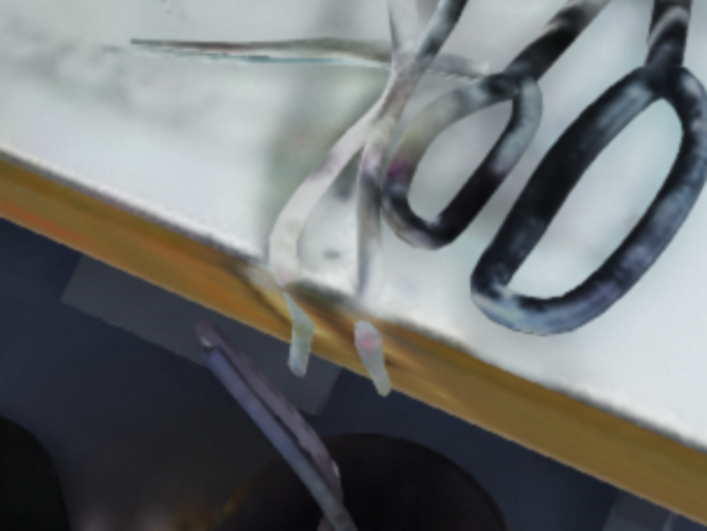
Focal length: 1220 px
What distance is there between the spot at pixel [513, 103] and the spot at pixel [703, 114]?
A. 4.8 inches
B. 3.0 inches
C. 1.9 inches
Answer: C
How much distance separates the camera from the spot at pixel [283, 411]?
A. 15.0 inches
B. 8.8 inches
Answer: A
Find which of the spot at pixel [19, 527] and the spot at pixel [513, 103] lies farther from the camera.
A. the spot at pixel [19, 527]
B. the spot at pixel [513, 103]
Answer: A
how far away is the spot at pixel [601, 114] from the camera in this shot
A. 37.6 inches
B. 12.5 inches
C. 7.2 inches
D. 21.7 inches
Answer: B
